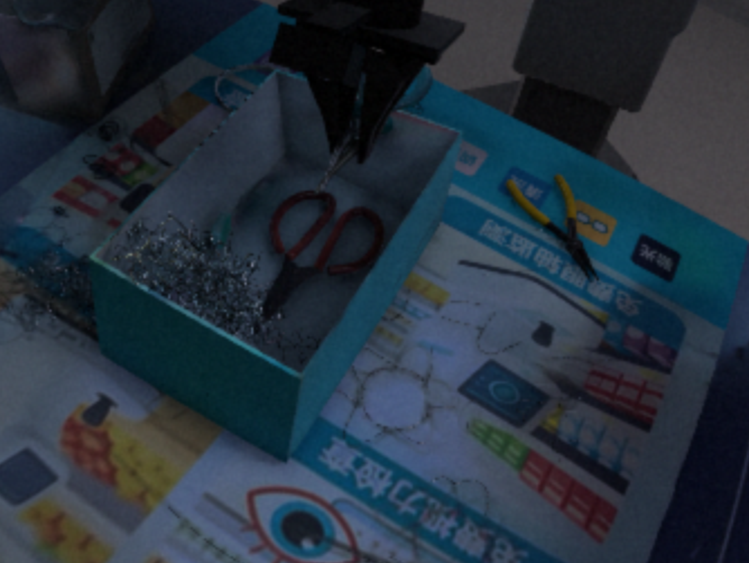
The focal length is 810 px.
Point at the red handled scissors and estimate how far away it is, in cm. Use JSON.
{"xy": [281, 292], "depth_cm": 62.6}
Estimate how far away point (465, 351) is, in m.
0.62
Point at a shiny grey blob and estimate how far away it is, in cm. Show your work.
Pixel: (75, 12)
Opposite edges: (11, 5), (96, 5)
Size in the image = 96 - 11 = 85 px
Physical size ~ 7.7 cm
Depth = focal length * physical size / size in the image = 810 * 7.7 / 85 = 73.4 cm
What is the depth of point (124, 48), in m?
0.81
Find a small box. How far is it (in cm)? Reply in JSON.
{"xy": [104, 50], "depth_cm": 76.2}
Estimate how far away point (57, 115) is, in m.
0.77
